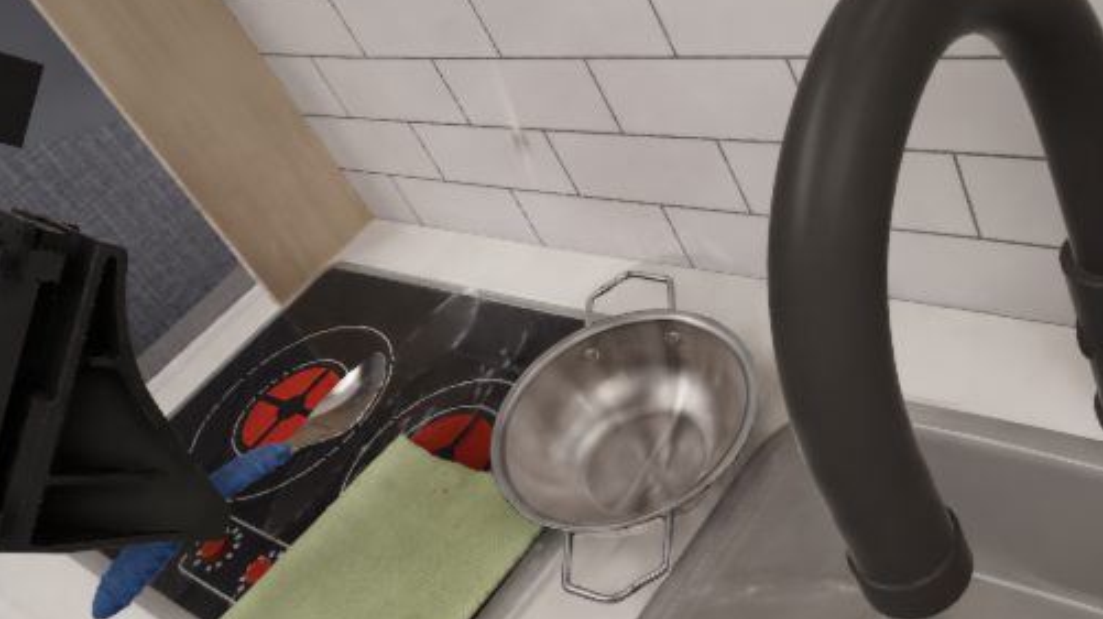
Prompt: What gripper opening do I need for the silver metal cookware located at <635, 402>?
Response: Approximately 9.7 cm

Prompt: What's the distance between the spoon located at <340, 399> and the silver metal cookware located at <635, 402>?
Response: Approximately 12.2 cm

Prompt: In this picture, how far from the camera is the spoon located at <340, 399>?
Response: Approximately 49.2 cm

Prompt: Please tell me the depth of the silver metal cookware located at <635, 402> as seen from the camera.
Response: Approximately 46.6 cm

